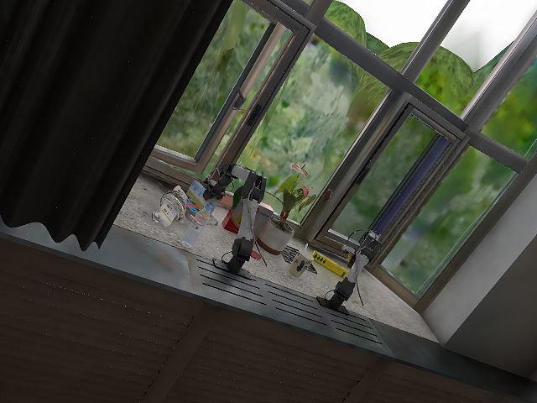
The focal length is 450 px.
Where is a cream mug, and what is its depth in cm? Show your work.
Position in the image: (295, 269)
Edge pixels: (292, 274), (308, 252)
Apparent span = sqrt((308 - 292)^2 + (274 - 252)^2) = 27 px
Physical span: about 15.2 cm
Depth = focal length * physical span / apparent span = 450 * 15.2 / 27 = 253.3 cm
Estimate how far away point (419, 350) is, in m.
2.50
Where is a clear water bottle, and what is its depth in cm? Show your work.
Position in the image: (201, 222)
Edge pixels: (185, 245), (206, 210)
Apparent span = sqrt((206 - 185)^2 + (245 - 210)^2) = 41 px
Physical span: about 19.1 cm
Depth = focal length * physical span / apparent span = 450 * 19.1 / 41 = 209.6 cm
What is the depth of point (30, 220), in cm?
142.2
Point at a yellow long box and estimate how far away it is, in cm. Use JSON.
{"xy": [321, 262], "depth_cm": 282.0}
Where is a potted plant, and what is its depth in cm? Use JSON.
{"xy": [268, 242], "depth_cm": 250.8}
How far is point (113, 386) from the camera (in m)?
1.85
